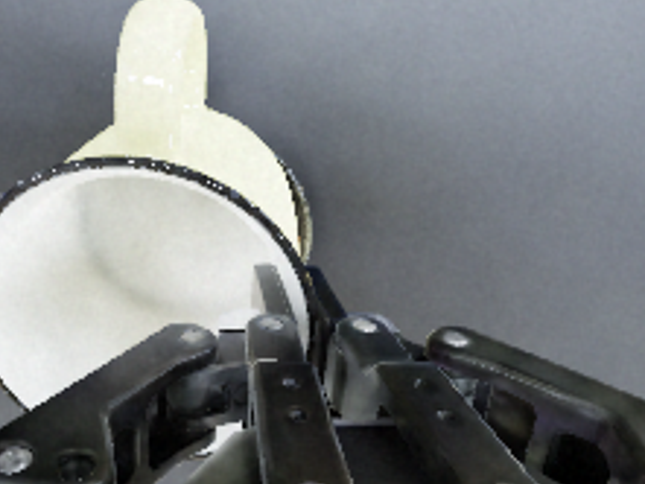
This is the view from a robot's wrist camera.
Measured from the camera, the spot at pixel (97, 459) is 7.9 centimeters away.
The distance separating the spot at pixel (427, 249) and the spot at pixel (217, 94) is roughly 11.0 centimeters.
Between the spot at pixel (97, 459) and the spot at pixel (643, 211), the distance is 24.1 centimeters.
